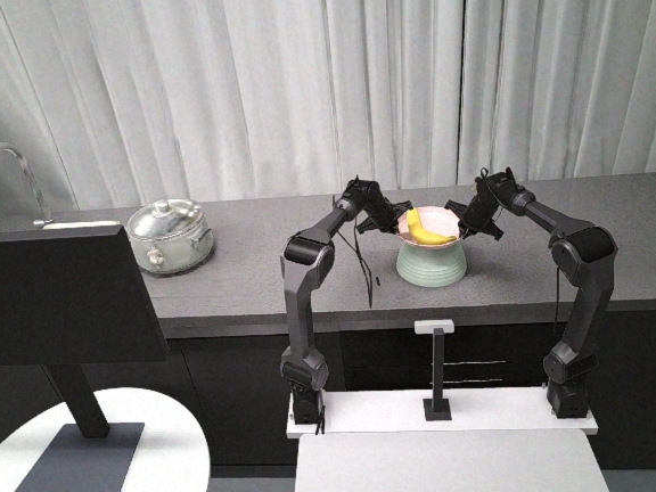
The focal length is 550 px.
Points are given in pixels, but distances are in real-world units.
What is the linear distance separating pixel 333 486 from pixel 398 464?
14.5 cm

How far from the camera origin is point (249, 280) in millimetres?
1562

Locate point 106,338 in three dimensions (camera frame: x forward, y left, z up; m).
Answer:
(1.079, 0.446, -0.187)

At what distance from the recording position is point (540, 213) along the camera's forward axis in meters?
1.10

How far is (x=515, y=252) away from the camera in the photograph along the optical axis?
1.56 m

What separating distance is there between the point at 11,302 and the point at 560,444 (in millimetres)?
1148

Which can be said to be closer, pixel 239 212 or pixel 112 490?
pixel 112 490

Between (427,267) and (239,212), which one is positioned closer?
(427,267)

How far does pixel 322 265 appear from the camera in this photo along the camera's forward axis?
109.6cm

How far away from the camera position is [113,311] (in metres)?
1.03

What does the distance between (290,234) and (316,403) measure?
25.71 inches

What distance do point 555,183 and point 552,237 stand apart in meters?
0.86

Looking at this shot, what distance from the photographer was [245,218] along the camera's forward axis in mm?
1848

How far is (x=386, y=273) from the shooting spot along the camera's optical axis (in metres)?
1.53

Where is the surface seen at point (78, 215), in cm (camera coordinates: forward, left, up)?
(198.1, 92.6, 11.2)

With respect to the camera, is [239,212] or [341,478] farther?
[239,212]

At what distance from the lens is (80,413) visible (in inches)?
50.16
